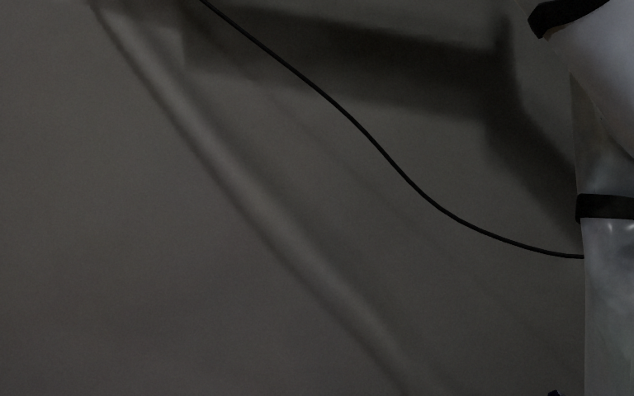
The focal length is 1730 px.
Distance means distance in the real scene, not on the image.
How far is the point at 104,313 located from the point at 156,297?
4.6 cm

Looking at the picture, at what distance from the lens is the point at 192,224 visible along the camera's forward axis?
1469 mm

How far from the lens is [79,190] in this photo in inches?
56.53

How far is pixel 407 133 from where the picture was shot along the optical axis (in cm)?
150.2

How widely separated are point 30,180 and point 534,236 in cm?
45.5

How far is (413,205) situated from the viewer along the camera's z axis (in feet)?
4.987

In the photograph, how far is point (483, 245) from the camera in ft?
5.076

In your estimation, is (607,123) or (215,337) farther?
(215,337)

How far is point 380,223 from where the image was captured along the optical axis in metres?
1.516

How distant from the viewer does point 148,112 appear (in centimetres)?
143.6

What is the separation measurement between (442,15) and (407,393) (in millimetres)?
343

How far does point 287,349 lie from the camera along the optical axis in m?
1.521

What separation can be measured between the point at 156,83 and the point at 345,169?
0.183 m

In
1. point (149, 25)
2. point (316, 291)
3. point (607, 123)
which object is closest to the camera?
point (607, 123)

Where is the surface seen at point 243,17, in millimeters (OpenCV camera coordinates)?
(-61, -150, 1438)

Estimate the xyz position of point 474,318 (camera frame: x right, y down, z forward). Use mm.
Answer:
(142, 108, 1562)

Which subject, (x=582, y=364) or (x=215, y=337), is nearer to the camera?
(x=215, y=337)

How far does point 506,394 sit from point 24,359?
443 millimetres

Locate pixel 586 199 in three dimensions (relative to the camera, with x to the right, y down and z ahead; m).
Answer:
(0.149, 0.001, 0.957)

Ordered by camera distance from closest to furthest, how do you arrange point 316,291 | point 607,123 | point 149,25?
point 607,123
point 149,25
point 316,291

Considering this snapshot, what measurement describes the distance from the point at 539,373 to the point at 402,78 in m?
0.313

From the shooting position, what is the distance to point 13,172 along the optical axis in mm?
1417

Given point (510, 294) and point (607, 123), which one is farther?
point (510, 294)
